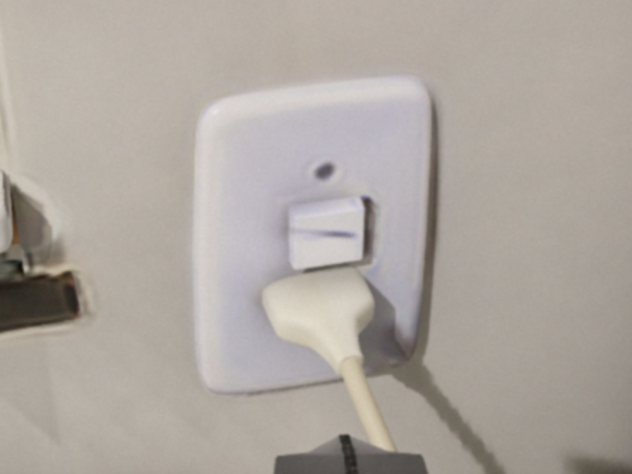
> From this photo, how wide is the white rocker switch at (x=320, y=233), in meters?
About 0.025 m, judging by the image.
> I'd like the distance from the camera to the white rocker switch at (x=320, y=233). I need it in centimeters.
The camera is 36.7 cm from the white rocker switch at (x=320, y=233).
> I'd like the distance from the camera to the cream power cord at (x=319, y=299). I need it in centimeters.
Roughly 36.9 cm.
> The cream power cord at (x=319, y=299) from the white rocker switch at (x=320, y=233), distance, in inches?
Just about 0.9 in.
